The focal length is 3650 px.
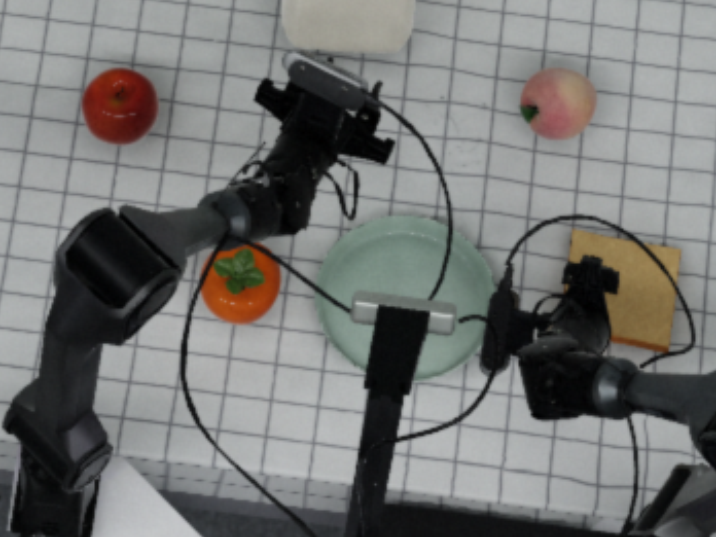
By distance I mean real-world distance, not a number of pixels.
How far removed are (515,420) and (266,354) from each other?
258mm

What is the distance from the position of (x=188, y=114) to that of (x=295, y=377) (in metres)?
0.313

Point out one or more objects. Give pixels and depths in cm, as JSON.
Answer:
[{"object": "pink peach", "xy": [570, 95], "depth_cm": 372.5}, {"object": "red apple", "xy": [124, 93], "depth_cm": 369.9}]

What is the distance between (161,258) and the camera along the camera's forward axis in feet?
10.719

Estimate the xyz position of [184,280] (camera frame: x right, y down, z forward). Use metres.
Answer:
(-0.176, 0.012, 3.690)

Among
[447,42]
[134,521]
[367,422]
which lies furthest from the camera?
[447,42]

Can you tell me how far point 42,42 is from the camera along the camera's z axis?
12.442 ft

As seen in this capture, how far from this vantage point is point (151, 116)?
3.703 m

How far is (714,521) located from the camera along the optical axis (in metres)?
3.384

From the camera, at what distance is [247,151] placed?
3.754 m

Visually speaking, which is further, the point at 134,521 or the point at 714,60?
the point at 714,60

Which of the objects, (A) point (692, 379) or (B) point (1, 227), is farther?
(B) point (1, 227)

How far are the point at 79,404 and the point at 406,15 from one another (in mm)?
597

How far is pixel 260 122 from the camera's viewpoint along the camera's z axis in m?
3.769

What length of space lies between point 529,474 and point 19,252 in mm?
563

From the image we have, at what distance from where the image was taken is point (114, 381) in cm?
364.0

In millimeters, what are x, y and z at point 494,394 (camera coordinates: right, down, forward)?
(137, 126, 3661)

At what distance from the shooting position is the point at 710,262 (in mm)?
3737
